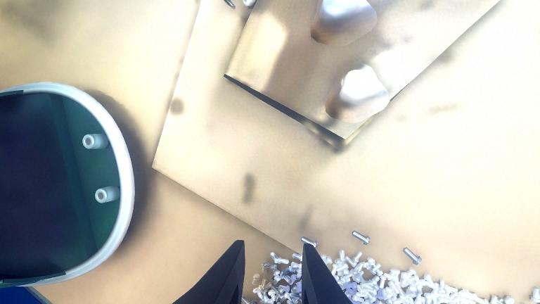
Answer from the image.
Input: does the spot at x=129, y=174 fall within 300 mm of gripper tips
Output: yes
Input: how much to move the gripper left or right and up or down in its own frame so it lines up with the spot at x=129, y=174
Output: left by 95 mm, down by 11 mm
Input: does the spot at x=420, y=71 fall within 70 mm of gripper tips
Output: no
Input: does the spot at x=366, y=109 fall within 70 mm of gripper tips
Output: no
